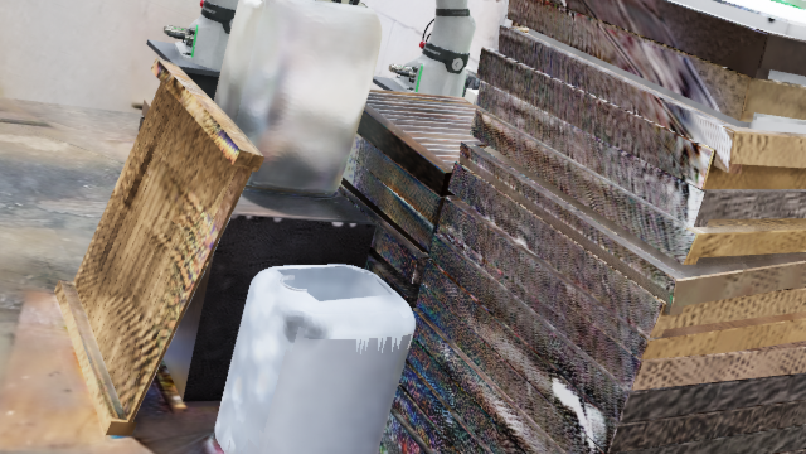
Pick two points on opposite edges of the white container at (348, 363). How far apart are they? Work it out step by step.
Physical size ≈ 30.2 cm
Edges: (235, 346), (397, 386)
Size in pixels = √((397 - 235)² + (386 - 346)²) = 167 px
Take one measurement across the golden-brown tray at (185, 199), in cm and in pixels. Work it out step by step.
Physical size ≈ 59.7 cm
Edges: (88, 387), (213, 100)
Size in pixels = √((213 - 88)² + (387 - 100)²) = 313 px
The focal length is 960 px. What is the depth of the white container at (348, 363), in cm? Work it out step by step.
Distance from the camera = focal length · physical size / size in pixels = 960 · 30.2 / 167 = 173.6 cm
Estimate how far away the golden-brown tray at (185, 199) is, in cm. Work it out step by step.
Distance from the camera = focal length · physical size / size in pixels = 960 · 59.7 / 313 = 183.1 cm
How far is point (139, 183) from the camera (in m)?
2.02
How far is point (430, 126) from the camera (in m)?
2.08
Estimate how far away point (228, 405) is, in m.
1.75
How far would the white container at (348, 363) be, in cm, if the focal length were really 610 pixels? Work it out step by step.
Distance from the camera = focal length · physical size / size in pixels = 610 · 30.2 / 167 = 110.3 cm
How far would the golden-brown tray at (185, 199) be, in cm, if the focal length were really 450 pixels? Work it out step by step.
Distance from the camera = focal length · physical size / size in pixels = 450 · 59.7 / 313 = 85.8 cm
